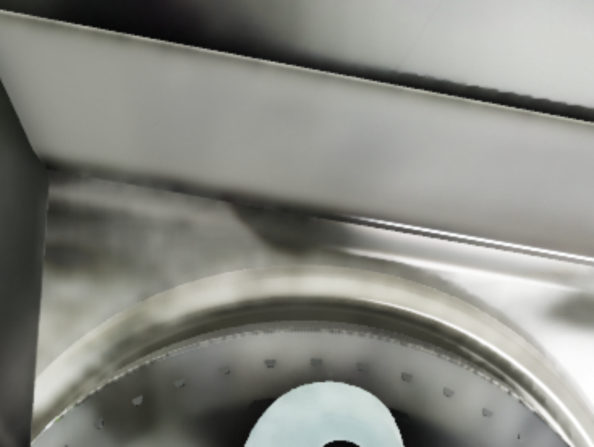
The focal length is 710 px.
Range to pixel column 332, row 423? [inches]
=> The depth is 4.3 inches.
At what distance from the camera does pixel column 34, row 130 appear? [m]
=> The camera is 0.128 metres from pixel column 34, row 130.
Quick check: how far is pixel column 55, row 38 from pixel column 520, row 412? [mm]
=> About 108 millimetres, straight-line.
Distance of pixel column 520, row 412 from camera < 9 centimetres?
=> No
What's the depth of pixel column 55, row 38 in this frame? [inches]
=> Approximately 5.2 inches.
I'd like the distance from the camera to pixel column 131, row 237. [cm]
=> 14.6 centimetres or so.
